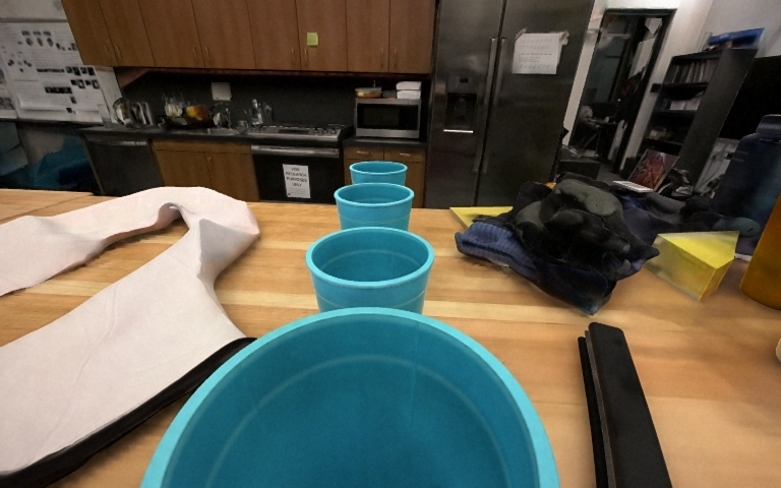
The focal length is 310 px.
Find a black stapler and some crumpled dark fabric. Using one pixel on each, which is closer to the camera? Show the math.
Black stapler: pixel (625, 459), depth ≈ 16.5 cm
Crumpled dark fabric: pixel (567, 281), depth ≈ 30.2 cm
Compare the depths: 16.5 < 30.2
Closer to the camera: black stapler
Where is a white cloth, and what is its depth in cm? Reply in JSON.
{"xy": [167, 330], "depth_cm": 25.7}
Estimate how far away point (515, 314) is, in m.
0.315
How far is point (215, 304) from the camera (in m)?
0.287
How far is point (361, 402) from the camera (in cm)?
10.6
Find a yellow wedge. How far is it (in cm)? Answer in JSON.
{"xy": [704, 261], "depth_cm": 33.3}
